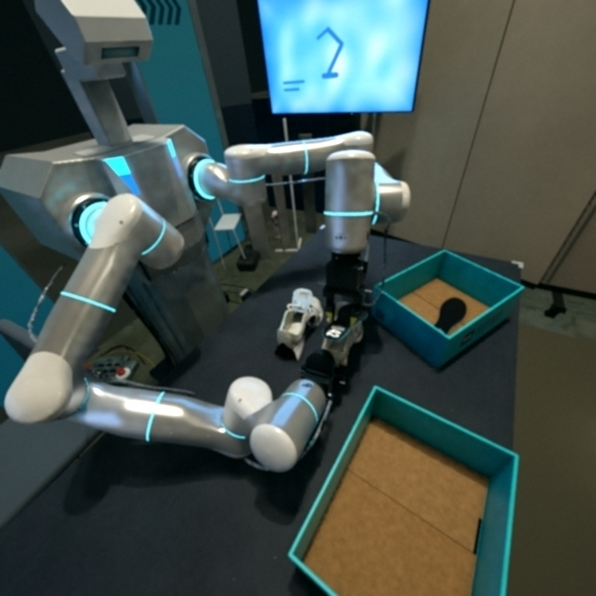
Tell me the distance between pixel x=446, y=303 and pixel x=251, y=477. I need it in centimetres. 87.3 centimeters
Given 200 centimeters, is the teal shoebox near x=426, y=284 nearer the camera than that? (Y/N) Y
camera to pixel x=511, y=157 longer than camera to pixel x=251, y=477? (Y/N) Y
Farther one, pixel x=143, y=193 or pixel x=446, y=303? Pixel x=446, y=303
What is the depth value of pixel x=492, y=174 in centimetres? 192.3 centimeters
